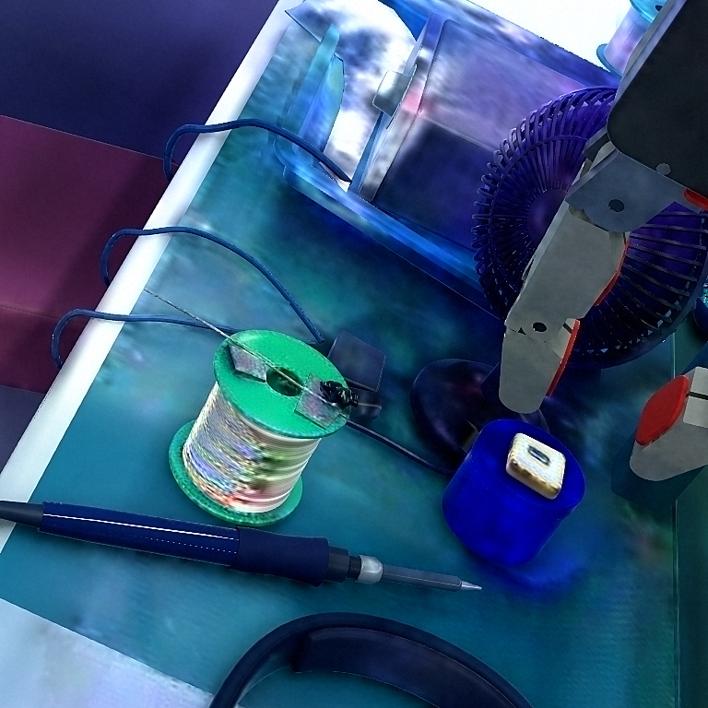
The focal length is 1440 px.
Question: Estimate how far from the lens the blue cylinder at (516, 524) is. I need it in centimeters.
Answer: 70.3

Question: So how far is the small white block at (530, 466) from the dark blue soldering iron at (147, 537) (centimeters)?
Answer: 19.5

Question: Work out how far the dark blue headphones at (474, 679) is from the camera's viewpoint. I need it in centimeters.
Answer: 61.7

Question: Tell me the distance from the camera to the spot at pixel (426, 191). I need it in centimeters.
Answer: 90.9

